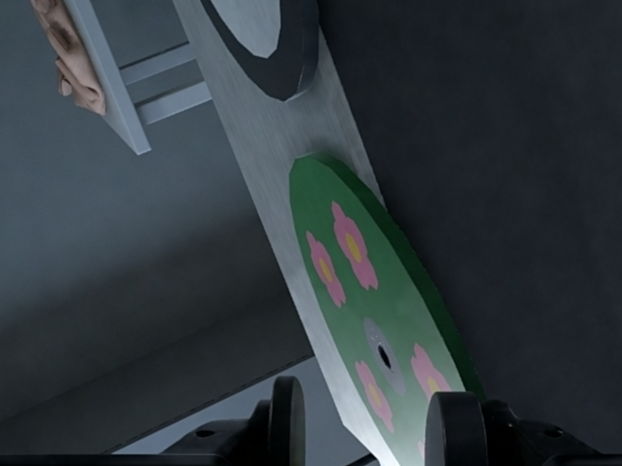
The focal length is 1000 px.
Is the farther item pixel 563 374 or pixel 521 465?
pixel 563 374

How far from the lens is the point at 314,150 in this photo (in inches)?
10.68

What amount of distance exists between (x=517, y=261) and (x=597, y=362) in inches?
1.53

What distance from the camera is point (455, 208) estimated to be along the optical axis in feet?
0.822

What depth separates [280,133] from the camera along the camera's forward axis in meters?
0.299

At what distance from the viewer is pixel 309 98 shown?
25.4cm

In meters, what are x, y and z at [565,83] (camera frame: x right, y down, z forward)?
(0.065, -0.039, 0.255)

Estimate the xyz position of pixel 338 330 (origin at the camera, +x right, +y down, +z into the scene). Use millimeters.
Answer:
(9, 31, 321)

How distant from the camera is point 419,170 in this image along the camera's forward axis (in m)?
0.246

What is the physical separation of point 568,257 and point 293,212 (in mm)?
88

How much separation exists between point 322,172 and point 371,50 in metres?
0.035

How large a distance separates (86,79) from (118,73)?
11.1cm

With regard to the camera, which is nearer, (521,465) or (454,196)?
(521,465)

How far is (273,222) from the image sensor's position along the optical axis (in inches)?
14.55

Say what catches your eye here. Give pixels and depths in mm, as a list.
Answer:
- green disc [388, 280]: 240 mm

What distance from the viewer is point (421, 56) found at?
243 mm

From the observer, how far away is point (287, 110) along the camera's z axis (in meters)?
0.280

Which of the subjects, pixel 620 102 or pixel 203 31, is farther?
pixel 203 31
